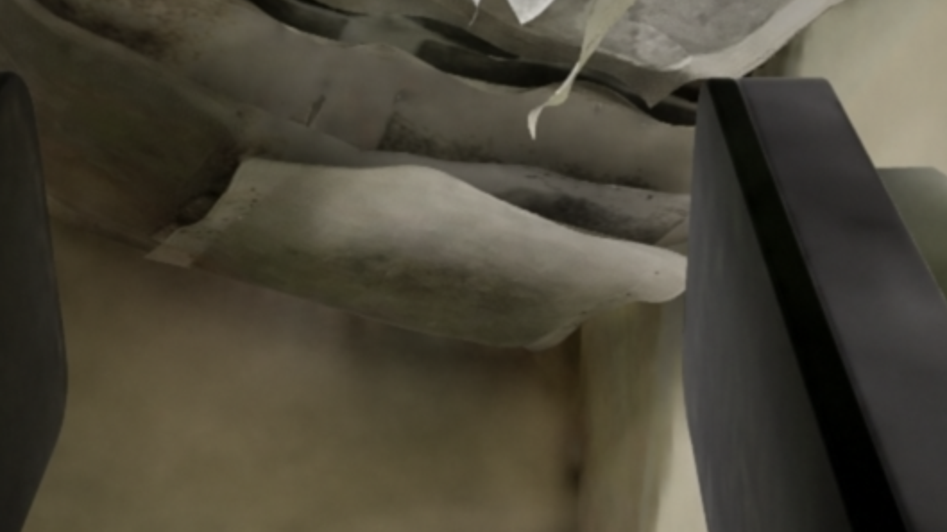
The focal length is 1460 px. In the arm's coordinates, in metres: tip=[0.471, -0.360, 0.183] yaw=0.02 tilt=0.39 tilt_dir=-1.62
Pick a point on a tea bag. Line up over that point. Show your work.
Tea bag: pixel (496, 249)
Going straight down, the gripper lands: above the picture
Offset right in the picture: about 0.003 m
Offset up in the picture: about -0.125 m
Picture right, in the arm's axes = (cos(yaw), sin(yaw)) = (cos(0.02), sin(0.02)) = (1.000, 0.020)
Picture up, in the arm's axes = (-sin(yaw), cos(yaw)) = (-0.020, 1.000)
Move = offset right * picture right + offset up * picture up = 0.003 * (1.000, 0.020) + (-0.125) * (-0.020, 1.000) = (0.005, -0.125) m
Target = tip + move = (0.471, -0.360) + (0.005, -0.125) = (0.476, -0.485) m
Length of the move = sqrt(0.005^2 + (-0.125)^2) = 0.125 m
Lined up to begin with (within 0.02 m)? 0.125 >= 0.02, so no
